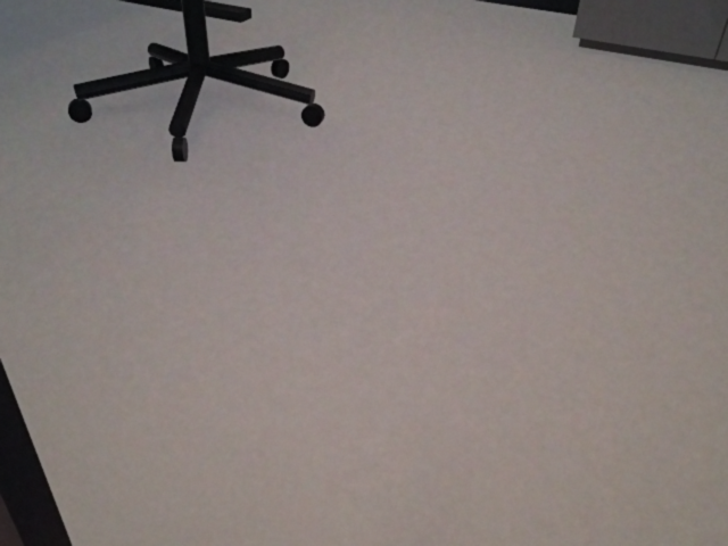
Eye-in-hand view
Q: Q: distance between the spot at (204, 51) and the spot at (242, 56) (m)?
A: 0.16 m
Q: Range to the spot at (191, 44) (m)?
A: 1.71 m
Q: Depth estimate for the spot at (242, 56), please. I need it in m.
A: 1.86 m
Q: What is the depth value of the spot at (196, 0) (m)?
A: 1.65 m
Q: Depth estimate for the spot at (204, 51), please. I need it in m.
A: 1.73 m
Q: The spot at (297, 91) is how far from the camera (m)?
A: 1.71 m
